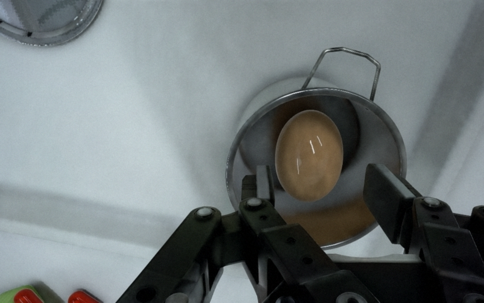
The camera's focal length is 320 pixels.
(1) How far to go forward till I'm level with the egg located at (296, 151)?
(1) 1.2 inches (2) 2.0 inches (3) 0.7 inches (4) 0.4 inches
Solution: (1) 1.2 inches
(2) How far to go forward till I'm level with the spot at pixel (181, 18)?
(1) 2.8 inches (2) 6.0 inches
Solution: (1) 2.8 inches
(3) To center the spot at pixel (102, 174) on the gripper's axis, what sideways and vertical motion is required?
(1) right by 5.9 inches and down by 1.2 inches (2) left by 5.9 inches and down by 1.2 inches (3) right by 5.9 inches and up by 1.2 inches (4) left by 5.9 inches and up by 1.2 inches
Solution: (2) left by 5.9 inches and down by 1.2 inches
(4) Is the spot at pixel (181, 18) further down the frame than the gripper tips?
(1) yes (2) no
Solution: (2) no
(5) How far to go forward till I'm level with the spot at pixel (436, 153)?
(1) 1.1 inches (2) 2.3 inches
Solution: (2) 2.3 inches
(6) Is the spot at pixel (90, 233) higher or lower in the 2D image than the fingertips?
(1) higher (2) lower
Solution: (2) lower
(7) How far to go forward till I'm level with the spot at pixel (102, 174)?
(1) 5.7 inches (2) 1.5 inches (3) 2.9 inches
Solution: (3) 2.9 inches
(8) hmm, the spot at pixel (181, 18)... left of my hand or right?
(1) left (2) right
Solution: (1) left
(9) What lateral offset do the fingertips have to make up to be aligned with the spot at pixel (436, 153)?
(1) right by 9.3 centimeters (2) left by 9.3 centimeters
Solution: (1) right by 9.3 centimeters
